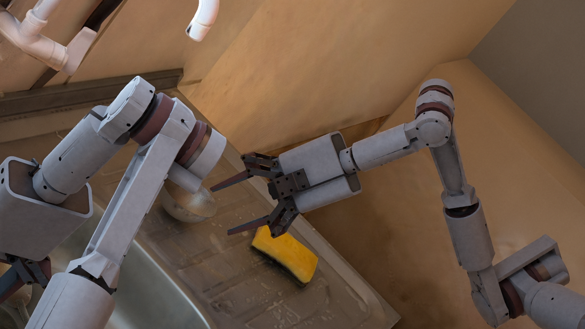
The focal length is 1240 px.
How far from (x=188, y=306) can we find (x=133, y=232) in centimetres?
65.3

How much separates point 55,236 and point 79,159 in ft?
0.35

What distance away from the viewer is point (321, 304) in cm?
181.1

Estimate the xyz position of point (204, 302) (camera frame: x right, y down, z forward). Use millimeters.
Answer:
(-115, 179, 1609)

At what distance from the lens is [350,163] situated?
1593 mm

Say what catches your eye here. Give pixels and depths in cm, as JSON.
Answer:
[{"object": "tap lever", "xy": [74, 51], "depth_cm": 142.5}]

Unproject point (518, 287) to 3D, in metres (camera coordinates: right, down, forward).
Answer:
(0.318, 0.174, 1.744)

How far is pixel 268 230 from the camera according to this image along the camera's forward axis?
1826 mm

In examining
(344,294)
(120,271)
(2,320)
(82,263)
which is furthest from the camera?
(344,294)

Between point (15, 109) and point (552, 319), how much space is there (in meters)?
0.76

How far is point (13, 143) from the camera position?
1600 mm

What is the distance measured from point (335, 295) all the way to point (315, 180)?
0.31m

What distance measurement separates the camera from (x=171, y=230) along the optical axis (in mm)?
1693

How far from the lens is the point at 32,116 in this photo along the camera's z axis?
1.66m

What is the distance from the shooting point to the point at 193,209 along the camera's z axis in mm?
1752

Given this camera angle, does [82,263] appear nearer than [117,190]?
Yes

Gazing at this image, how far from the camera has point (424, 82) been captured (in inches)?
63.51

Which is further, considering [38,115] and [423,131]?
[38,115]
